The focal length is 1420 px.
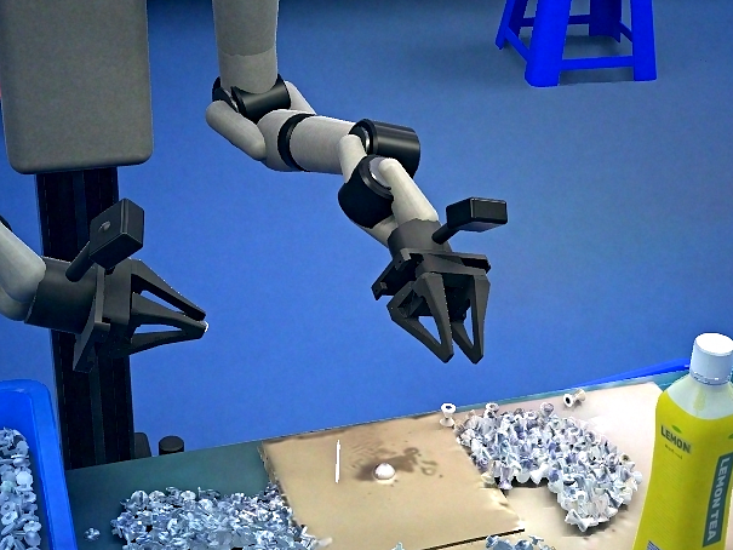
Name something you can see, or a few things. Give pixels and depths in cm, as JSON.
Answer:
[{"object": "yellow drink bottle", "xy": [693, 416], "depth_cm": 109.2}]

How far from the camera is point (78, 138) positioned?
1645 mm

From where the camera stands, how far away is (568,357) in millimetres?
2893

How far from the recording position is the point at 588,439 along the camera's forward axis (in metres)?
1.33

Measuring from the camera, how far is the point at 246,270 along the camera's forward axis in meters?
3.17

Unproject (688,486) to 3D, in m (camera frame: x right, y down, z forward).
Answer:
(0.253, 0.166, 1.118)

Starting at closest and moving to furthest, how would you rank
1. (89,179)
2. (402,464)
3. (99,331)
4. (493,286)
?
(99,331) < (402,464) < (89,179) < (493,286)

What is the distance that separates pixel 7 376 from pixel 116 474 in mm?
1546

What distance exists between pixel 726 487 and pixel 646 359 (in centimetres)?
178.5

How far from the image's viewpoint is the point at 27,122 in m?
1.62

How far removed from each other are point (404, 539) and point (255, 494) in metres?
0.15

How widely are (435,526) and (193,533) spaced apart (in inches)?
8.23

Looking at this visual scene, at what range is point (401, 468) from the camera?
1.30 metres

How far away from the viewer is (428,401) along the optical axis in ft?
9.00

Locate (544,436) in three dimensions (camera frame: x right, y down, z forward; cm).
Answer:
(16.7, 15.2, 133.4)

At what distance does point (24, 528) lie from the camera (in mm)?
1146

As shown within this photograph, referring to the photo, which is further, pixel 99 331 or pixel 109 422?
pixel 109 422

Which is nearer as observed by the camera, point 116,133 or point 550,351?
point 116,133
